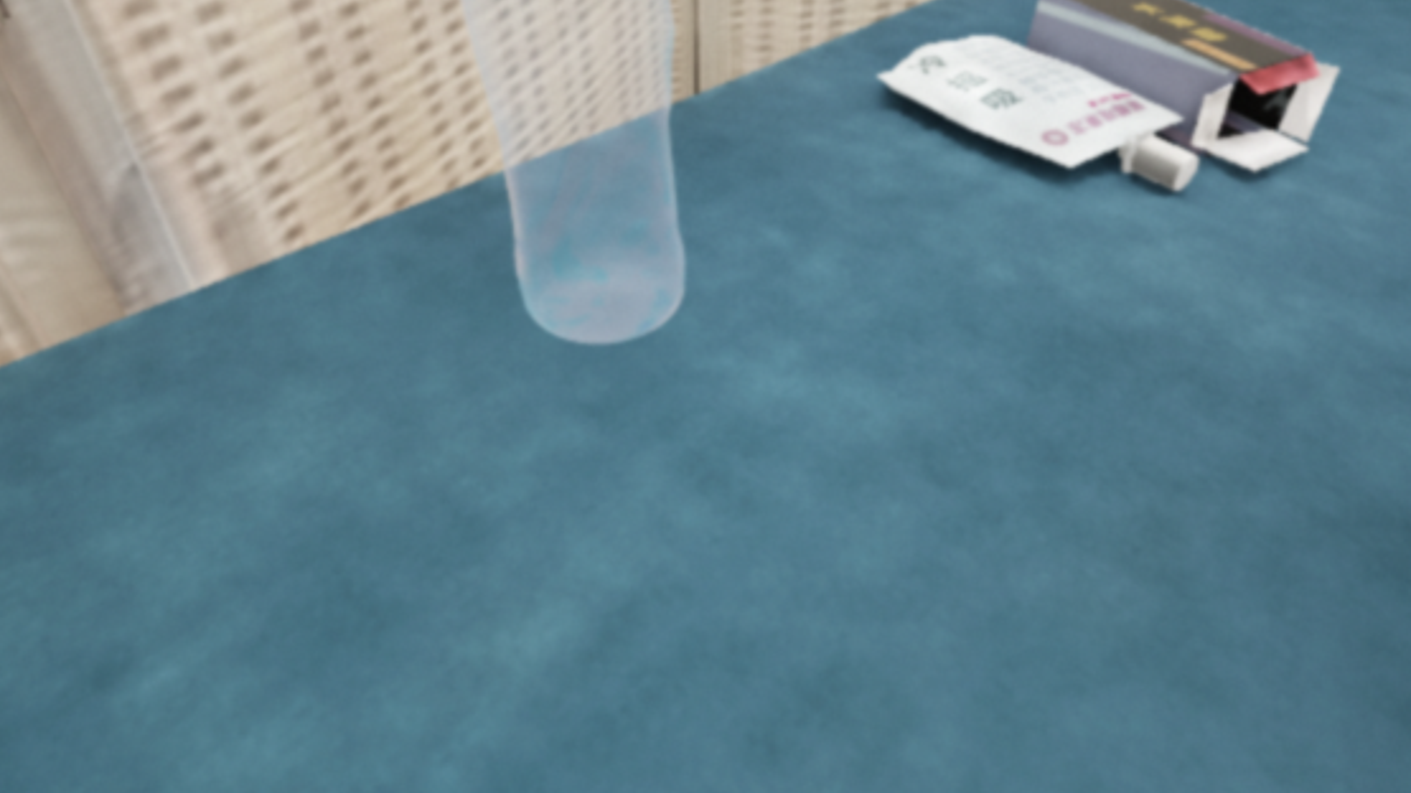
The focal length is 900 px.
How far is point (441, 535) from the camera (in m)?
0.239
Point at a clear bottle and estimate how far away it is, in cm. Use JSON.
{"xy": [591, 176], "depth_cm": 25.0}
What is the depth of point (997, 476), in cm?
25.7
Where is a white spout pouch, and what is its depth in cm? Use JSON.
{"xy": [1076, 123], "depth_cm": 38.6}
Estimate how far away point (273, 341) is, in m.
0.296
